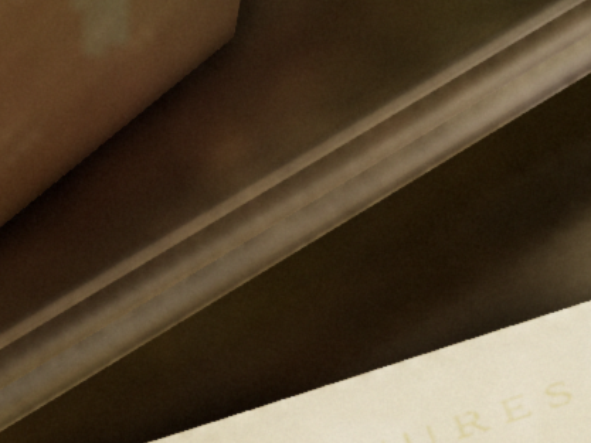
Based on this photo, what's the distance between the surface at [72, 439] and the surface at [569, 58]?
(A) 2.6 in
(B) 1.3 in
=> A
Checking: how far is the surface at [464, 360] from my camera right now?
(A) 7.0 in
(B) 4.5 in
(C) 10.7 in
=> B
The surface at [152, 166] — depth?
(A) 2.8 in
(B) 5.3 in
=> B
Assess if the surface at [112, 74] is at a larger distance from the camera than the surface at [569, 58].
(A) Yes
(B) No
=> B
Give an estimate of the distance between the surface at [115, 121] and the surface at [112, 74]. Give it in inches.
=> 0.4 in
Please report the distance between the lens and the surface at [72, 439].
(A) 5.1 in
(B) 3.2 in
(C) 1.2 in
(D) 2.0 in
=> A
what depth is the surface at [549, 54] at
(A) 1.8 in
(B) 10.5 in
(C) 5.8 in
(D) 3.2 in
=> C
Is the surface at [115, 121] less than 12 in out from the lens?
(A) No
(B) Yes
=> B
